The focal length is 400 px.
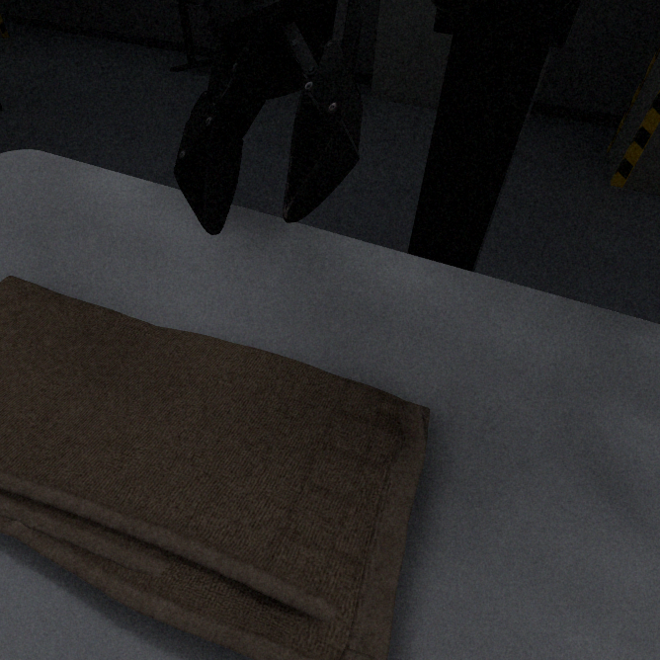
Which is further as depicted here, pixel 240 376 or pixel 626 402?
pixel 626 402

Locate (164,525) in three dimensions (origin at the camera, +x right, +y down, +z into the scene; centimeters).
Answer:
(-9.0, 10.6, 21.6)

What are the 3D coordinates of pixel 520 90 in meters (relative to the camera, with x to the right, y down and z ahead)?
(0.306, -0.383, 0.653)

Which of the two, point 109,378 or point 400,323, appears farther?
point 400,323

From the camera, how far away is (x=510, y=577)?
0.729 ft

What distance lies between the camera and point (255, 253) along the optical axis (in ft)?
1.510

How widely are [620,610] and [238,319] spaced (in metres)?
0.334

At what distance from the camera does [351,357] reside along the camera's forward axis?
0.345 m

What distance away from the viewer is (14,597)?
20.5 cm

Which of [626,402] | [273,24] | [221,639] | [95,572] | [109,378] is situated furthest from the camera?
[626,402]

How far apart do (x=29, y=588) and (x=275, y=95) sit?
331 mm

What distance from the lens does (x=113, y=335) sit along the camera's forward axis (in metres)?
0.324

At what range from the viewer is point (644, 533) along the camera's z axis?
24.4 cm

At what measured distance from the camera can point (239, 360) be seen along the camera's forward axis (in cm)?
30.9

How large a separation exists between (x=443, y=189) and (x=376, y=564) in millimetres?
740

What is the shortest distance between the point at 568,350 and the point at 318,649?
0.318 m

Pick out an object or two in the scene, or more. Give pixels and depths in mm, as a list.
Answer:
- tan towel [224,454]: 249 mm

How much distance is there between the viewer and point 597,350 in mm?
368
